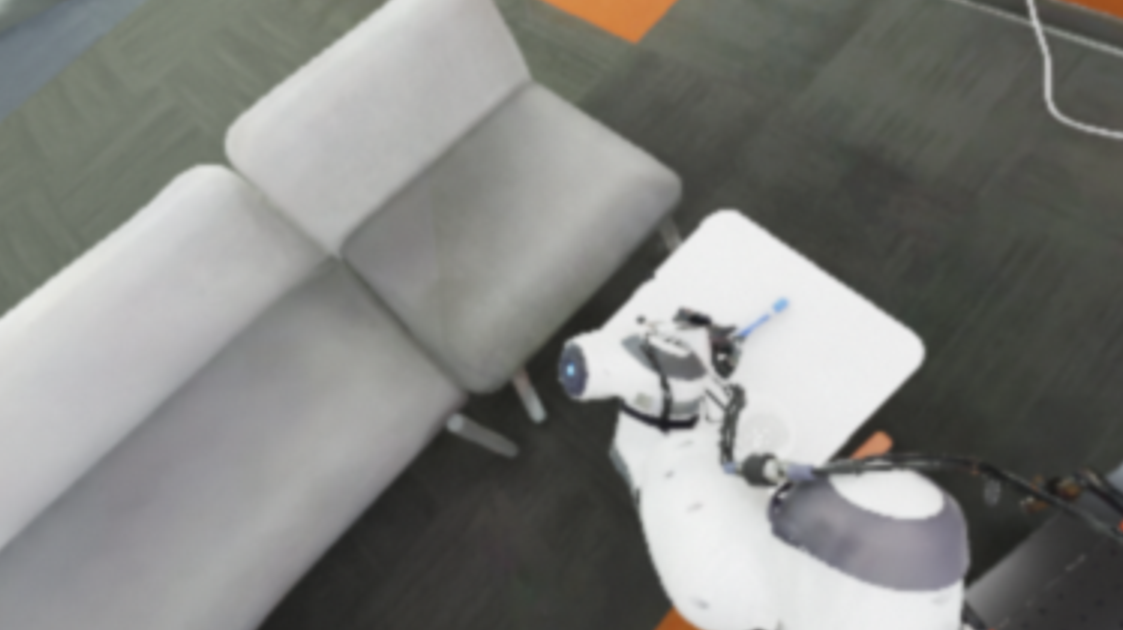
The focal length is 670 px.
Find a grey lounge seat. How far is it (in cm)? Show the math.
Location: (499, 265)
Opposite edges: (330, 45), (585, 299)
Size in pixels = sqrt((585 - 330)**2 + (299 - 45)**2) = 360 px
True size ~ 75.8 cm
Distance from the camera = focal length * true size / size in pixels = 670 * 75.8 / 360 = 141.1 cm
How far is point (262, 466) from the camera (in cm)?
143.0
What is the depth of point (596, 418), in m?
1.742
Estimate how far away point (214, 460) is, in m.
1.473
